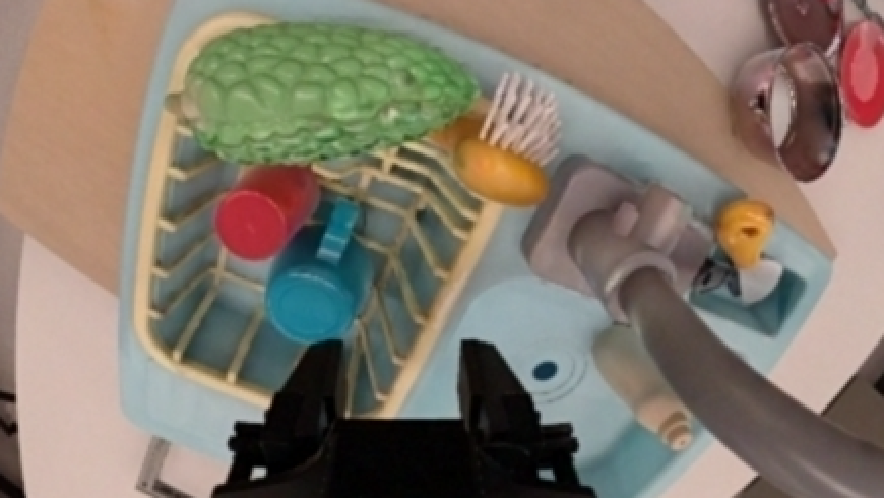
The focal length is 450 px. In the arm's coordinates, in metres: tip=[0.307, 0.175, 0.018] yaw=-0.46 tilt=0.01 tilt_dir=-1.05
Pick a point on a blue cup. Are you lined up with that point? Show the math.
Blue cup: at (309, 297)
Going straight down, the gripper lands at: (403, 286)
Gap right in the picture ≈ -0.045 m
Gap up in the picture ≈ -0.002 m
Picture right, in the arm's axes = (cos(yaw), sin(yaw)) = (cos(-0.46), sin(-0.46)) = (0.896, -0.444)
Picture up, in the arm's axes = (-sin(yaw), cos(yaw)) = (0.444, 0.896)
Move = gap right × picture right + gap up × picture up = -0.045 × (0.896, -0.444) + (-0.002) × (0.444, 0.896) = (-0.041, 0.018) m
Goal = tip + move = (0.307, 0.175) + (-0.041, 0.018) = (0.266, 0.193) m
Length of the move = √((-0.041)² + 0.018²) = 0.045 m
Lined up (within 0.02 m)? 0.045 ≥ 0.02, so no
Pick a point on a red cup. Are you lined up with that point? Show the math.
Red cup: at (275, 212)
Going straight down, the gripper lands at: (403, 286)
Gap right in the picture ≈ -0.053 m
Gap up in the picture ≈ 0.045 m
Picture right, in the arm's axes = (cos(yaw), sin(yaw)) = (cos(-0.46), sin(-0.46)) = (0.896, -0.444)
Picture up, in the arm's axes = (-sin(yaw), cos(yaw)) = (0.444, 0.896)
Move = gap right × picture right + gap up × picture up = -0.053 × (0.896, -0.444) + 0.045 × (0.444, 0.896) = (-0.028, 0.064) m
Goal = tip + move = (0.307, 0.175) + (-0.028, 0.064) = (0.279, 0.239) m
Length of the move = √((-0.028)² + 0.064²) = 0.070 m
Lined up (within 0.02 m)? 0.070 ≥ 0.02, so no
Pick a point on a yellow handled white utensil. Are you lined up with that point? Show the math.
Yellow handled white utensil: at (736, 236)
Going straight down, the gripper lands at: (403, 286)
Gap right in the picture ≈ 0.151 m
Gap up in the picture ≈ 0.040 m
Picture right, in the arm's axes = (cos(yaw), sin(yaw)) = (cos(-0.46), sin(-0.46)) = (0.896, -0.444)
Picture up, in the arm's axes = (-sin(yaw), cos(yaw)) = (0.444, 0.896)
Move = gap right × picture right + gap up × picture up = 0.151 × (0.896, -0.444) + 0.040 × (0.444, 0.896) = (0.153, -0.031) m
Goal = tip + move = (0.307, 0.175) + (0.153, -0.031) = (0.460, 0.144) m
Length of the move = √(0.153² + (-0.031)²) = 0.156 m
Lined up (within 0.02 m)? 0.156 ≥ 0.02, so no
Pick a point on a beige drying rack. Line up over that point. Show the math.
Beige drying rack: at (468, 257)
Going straight down, the gripper lands at: (403, 286)
Gap right in the picture ≈ 0.026 m
Gap up in the picture ≈ 0.028 m
Picture right, in the arm's axes = (cos(yaw), sin(yaw)) = (cos(-0.46), sin(-0.46)) = (0.896, -0.444)
Picture up, in the arm's axes = (-sin(yaw), cos(yaw)) = (0.444, 0.896)
Move = gap right × picture right + gap up × picture up = 0.026 × (0.896, -0.444) + 0.028 × (0.444, 0.896) = (0.036, 0.014) m
Goal = tip + move = (0.307, 0.175) + (0.036, 0.014) = (0.343, 0.189) m
Length of the move = √(0.036² + 0.014²) = 0.039 m
Lined up already (within 0.02 m)? 0.039 ≥ 0.02, so no
